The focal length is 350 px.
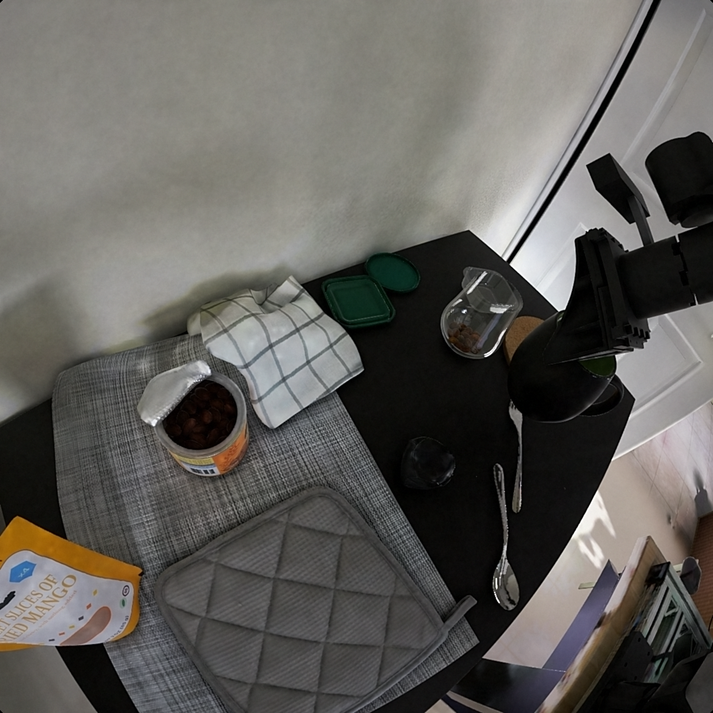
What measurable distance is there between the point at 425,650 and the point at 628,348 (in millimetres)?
328

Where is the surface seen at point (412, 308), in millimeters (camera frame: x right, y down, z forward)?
(82, -70, 498)

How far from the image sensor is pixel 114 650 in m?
0.175

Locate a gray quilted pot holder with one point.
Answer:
(234,603)

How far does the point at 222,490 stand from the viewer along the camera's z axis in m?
0.297

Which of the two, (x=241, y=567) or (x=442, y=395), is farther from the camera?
(x=442, y=395)

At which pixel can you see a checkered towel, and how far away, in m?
[272,318], 0.336 m

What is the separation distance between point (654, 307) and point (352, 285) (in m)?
0.382

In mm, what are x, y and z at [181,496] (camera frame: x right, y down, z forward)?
(-166, 133, 283)

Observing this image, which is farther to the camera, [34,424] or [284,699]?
[34,424]

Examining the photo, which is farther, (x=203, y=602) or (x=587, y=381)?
(x=587, y=381)

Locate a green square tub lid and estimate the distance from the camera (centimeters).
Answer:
(373, 307), 47.5 centimeters

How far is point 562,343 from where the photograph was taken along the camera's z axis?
0.277m

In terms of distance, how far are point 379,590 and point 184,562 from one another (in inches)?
6.93

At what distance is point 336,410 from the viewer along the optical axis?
0.375m

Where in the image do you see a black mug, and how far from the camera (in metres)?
(563,389), 0.289 metres

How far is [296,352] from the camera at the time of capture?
14.08 inches

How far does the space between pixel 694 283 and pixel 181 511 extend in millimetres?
462

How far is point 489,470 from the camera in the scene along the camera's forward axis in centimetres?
37.5

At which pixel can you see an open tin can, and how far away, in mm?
[181,378], 277 mm

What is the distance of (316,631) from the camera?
23.1 cm

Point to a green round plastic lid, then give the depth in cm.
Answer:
(400, 270), 53.8 cm

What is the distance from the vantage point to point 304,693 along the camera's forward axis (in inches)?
7.60
